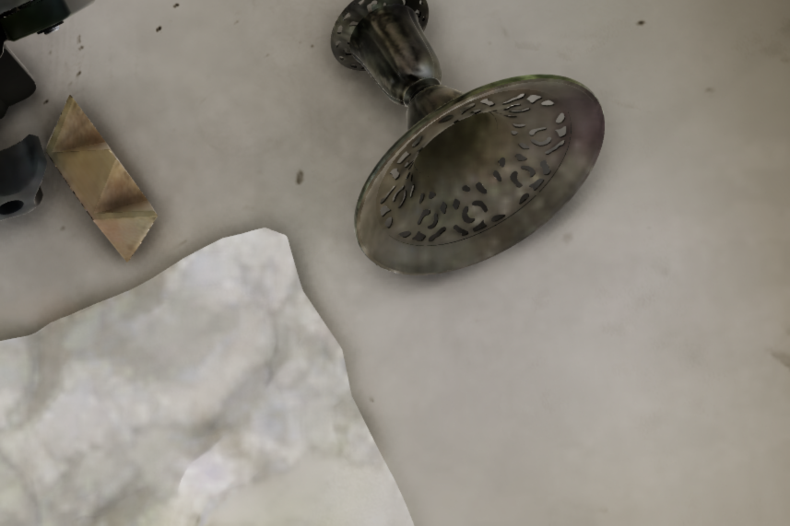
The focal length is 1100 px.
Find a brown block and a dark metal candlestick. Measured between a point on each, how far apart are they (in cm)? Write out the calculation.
Brown block: at (81, 171), depth ≈ 42.4 cm
Dark metal candlestick: at (463, 155), depth ≈ 40.3 cm
Difference in the image plane ≈ 14.5 cm
Depth difference = 42.4 − 40.3 = 2.1 cm
Straight-line distance = √(difference in the image plane² + depth difference²) = √(14.5² + 2.1²) = 14.7 cm
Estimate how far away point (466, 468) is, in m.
0.393
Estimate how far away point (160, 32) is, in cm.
46.3
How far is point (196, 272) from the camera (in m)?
0.419
